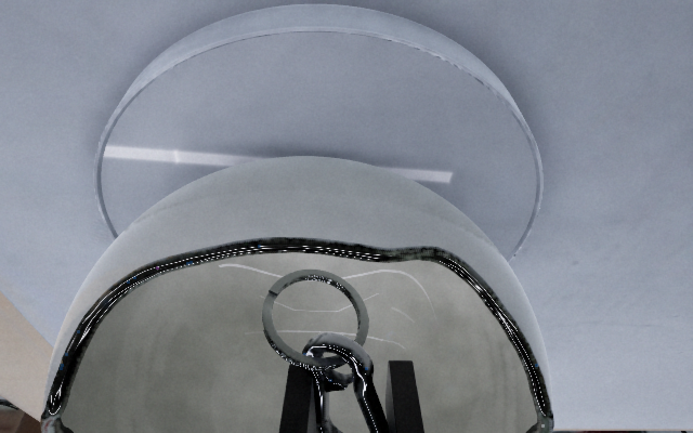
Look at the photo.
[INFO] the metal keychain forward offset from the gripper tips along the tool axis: 1.8 cm
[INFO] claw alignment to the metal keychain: 0.6 cm left, 2.6 cm up
